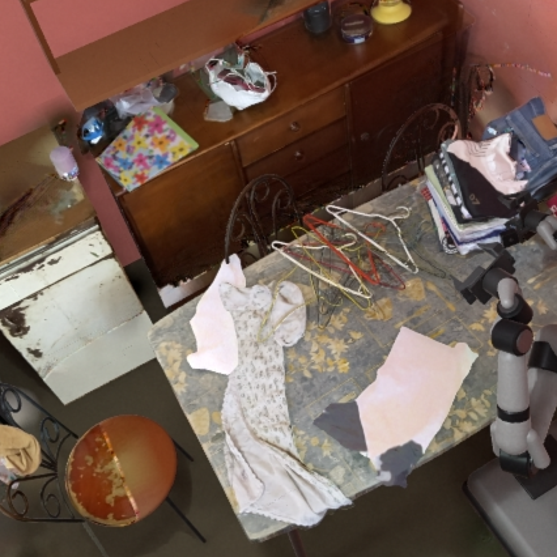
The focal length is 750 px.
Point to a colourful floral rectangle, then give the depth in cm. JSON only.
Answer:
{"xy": [149, 127], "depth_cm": 274.5}

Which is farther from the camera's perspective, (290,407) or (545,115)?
(545,115)

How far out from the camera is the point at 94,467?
8.114 ft

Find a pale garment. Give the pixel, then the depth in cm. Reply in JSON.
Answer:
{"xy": [219, 334], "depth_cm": 226.3}

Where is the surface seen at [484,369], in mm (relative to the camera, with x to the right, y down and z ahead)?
(576, 254, 2103)

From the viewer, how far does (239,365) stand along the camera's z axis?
2.199 m

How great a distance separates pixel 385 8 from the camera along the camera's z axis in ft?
9.479

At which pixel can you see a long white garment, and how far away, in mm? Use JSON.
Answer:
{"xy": [286, 487], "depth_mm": 1969}

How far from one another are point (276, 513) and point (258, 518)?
0.050 m

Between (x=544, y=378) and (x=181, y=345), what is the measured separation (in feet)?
3.567

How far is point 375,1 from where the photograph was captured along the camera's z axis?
292.5 centimetres

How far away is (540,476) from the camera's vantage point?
2.518 meters

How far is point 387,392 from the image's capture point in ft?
6.855

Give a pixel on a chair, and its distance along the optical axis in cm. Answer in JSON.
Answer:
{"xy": [130, 449], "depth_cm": 249.4}

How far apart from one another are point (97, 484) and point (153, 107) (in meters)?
1.361

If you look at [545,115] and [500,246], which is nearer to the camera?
[500,246]

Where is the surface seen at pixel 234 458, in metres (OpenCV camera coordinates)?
(-0.118, 0.485, 2.038)

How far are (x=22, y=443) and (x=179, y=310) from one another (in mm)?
597

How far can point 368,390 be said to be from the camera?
210.3 cm

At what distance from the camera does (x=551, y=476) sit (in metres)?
2.513
